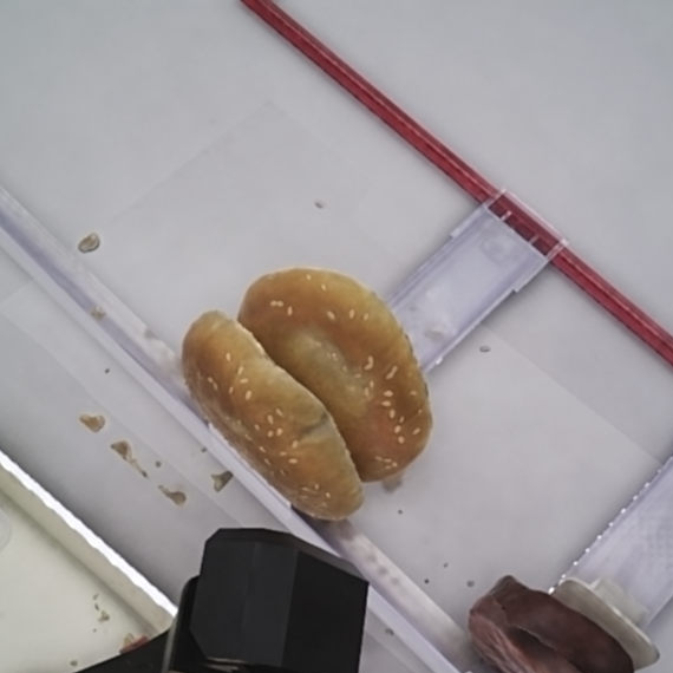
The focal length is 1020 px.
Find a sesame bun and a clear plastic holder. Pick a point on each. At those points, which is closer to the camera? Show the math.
Sesame bun: pixel (293, 453), depth ≈ 33.8 cm
Clear plastic holder: pixel (443, 315), depth ≈ 44.0 cm
Depths: 33.8 < 44.0
Closer to the camera: sesame bun
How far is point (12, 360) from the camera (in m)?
0.428
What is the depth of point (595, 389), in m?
0.437
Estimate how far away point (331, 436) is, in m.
0.337
